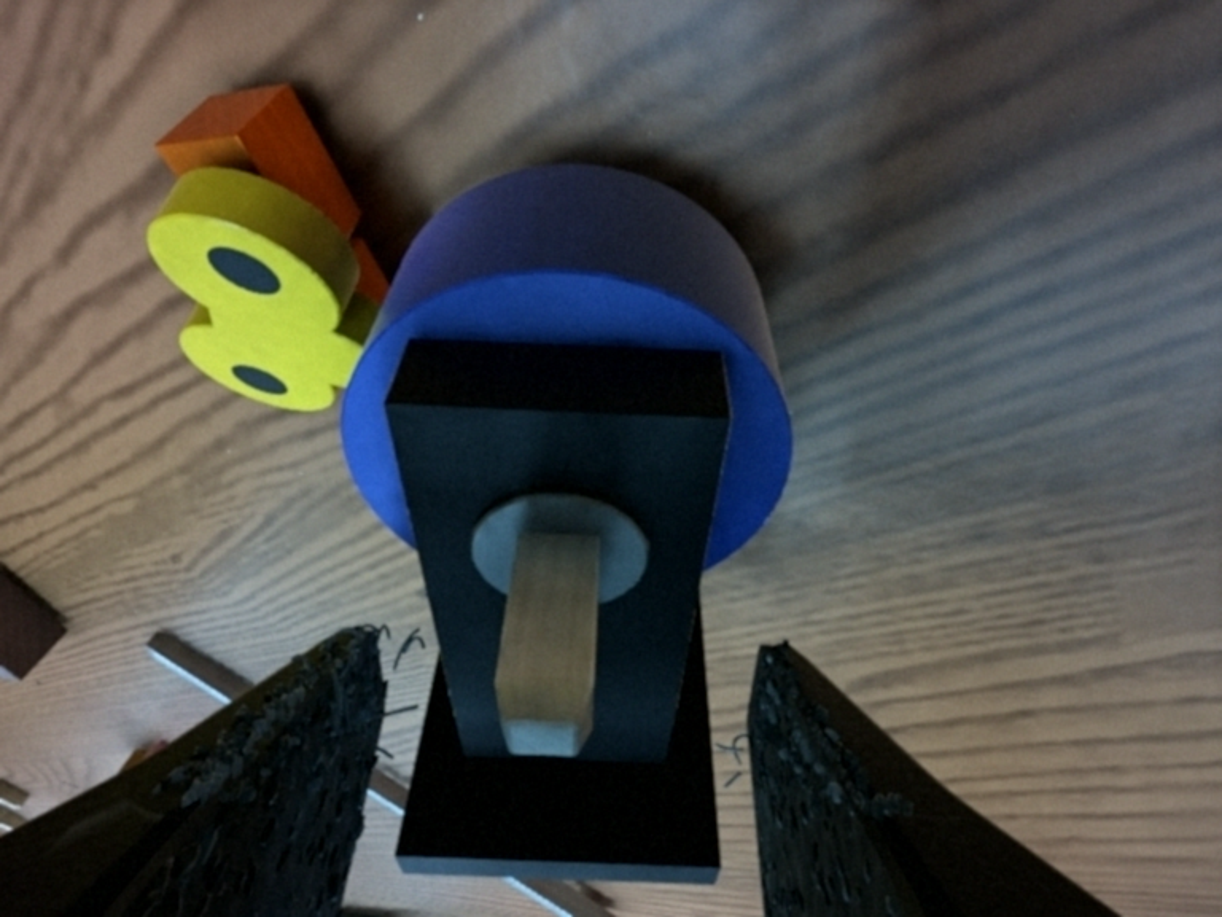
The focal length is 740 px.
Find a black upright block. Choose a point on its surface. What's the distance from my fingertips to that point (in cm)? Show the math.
Where the fingertips would meet: pixel (568, 672), depth ~ 9.7 cm
Black upright block: pixel (497, 349), depth ~ 6.9 cm
Ahead = object depth - fingertip depth = 6.9 - 9.7 = -2.8 cm
Right of the fingertips ~ -0.5 cm
Down from the fingertips ~ -3.8 cm
Distance = sqrt(ahead**2 + right**2 + down**2) = sqrt((-2.8)**2 + (-0.5)**2 + (-3.8)**2) = 4.7 cm
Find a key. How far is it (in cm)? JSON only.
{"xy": [288, 280], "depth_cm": 9.3}
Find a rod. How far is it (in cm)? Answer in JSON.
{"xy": [206, 672], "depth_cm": 25.9}
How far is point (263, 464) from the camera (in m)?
0.168
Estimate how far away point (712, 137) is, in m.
0.090
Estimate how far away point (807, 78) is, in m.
0.083
